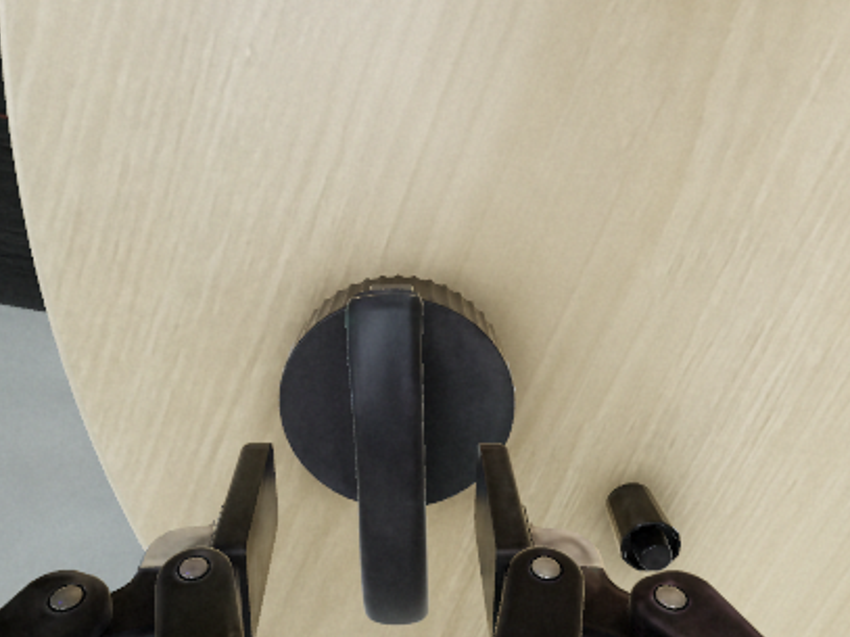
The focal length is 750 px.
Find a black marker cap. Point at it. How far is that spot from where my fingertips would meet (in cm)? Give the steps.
Where the fingertips would meet: at (377, 473), depth ≈ 16.9 cm
Black marker cap: at (629, 502), depth ≈ 23.5 cm
Forward = object depth − fingertip depth = 23.5 − 16.9 = 6.6 cm
Right of the fingertips ≈ 7.7 cm
Down from the fingertips ≈ 2.4 cm
Distance = √(forward² + right² + down²) = √(6.6² + 7.7² + 2.4²) = 10.4 cm
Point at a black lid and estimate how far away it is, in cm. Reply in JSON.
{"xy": [431, 358], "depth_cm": 20.9}
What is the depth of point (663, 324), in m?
0.226
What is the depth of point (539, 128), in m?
0.208
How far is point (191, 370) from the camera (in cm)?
23.6
